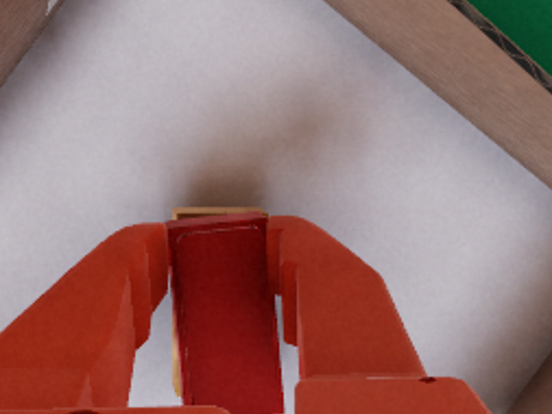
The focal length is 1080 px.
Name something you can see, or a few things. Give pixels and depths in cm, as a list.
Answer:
- red toy brick [217,338]: 16.5 cm

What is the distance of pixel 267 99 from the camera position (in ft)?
0.626

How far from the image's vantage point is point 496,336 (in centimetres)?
20.2

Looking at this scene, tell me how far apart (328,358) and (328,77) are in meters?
0.077

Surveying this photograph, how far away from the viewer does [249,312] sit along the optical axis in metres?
0.165

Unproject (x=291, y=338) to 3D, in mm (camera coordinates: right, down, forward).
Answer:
(2, 19, 156)

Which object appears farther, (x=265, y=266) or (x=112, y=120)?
(x=112, y=120)

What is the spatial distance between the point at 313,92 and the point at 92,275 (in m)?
0.064

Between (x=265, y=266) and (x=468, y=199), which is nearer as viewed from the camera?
(x=265, y=266)

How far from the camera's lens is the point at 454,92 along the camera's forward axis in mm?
184

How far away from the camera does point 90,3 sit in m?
0.184

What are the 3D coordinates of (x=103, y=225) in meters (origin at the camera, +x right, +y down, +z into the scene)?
(-0.030, 0.003, 0.188)

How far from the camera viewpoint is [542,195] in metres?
0.201

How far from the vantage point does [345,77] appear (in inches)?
7.59

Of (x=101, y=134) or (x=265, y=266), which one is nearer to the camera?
(x=265, y=266)

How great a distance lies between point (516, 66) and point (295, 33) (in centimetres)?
5.7

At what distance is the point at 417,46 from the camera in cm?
17.3
